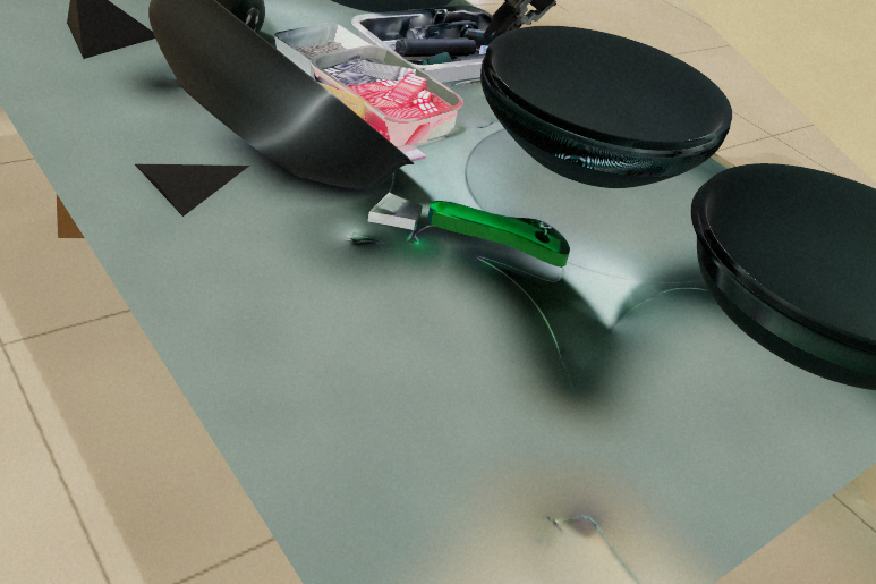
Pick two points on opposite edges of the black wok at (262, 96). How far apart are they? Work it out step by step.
Real span ≈ 28.7 cm
Edges: (149, 6), (375, 186)
Span in pixels = sqrt((375 - 149)^2 + (186 - 6)^2) = 289 px
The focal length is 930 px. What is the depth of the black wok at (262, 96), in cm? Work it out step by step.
Distance = focal length * real span / span in pixels = 930 * 28.7 / 289 = 92.4 cm
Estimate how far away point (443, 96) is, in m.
1.220
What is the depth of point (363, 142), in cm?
91.7
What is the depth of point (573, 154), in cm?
106.9
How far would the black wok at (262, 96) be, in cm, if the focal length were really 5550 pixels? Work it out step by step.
Distance = focal length * real span / span in pixels = 5550 * 28.7 / 289 = 551.2 cm
